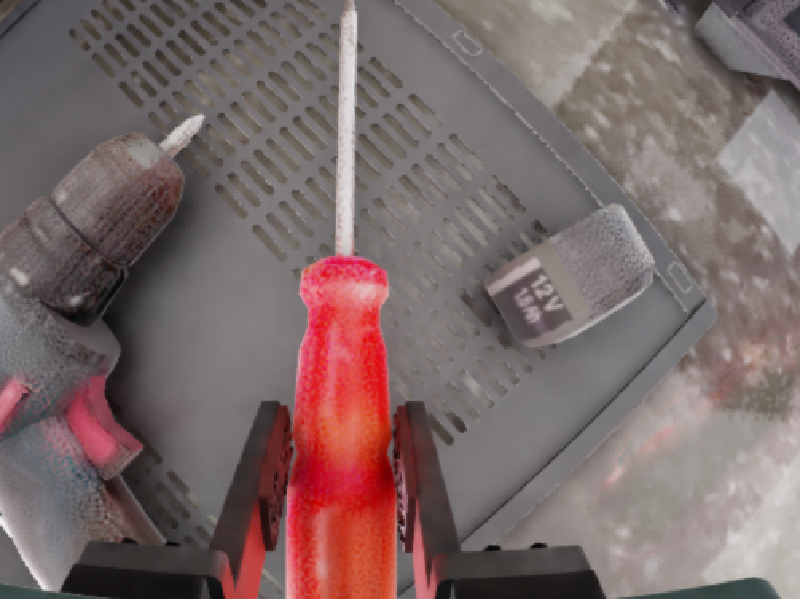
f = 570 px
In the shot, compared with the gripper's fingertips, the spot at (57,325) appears higher.
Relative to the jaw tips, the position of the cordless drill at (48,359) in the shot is higher.
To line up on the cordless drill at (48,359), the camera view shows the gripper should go up.
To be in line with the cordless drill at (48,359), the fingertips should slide 98 millimetres to the left.
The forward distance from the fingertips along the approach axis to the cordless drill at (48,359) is 21 millimetres.
